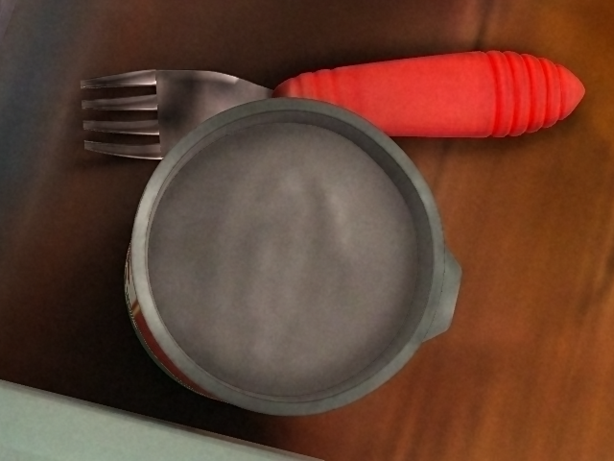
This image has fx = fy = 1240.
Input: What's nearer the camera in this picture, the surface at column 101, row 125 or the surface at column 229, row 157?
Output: the surface at column 229, row 157
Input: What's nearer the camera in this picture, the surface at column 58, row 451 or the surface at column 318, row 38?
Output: the surface at column 58, row 451
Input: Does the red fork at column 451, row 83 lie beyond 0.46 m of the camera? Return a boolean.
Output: false
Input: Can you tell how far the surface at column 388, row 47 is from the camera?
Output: 0.333 m
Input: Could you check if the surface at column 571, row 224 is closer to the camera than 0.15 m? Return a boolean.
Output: false
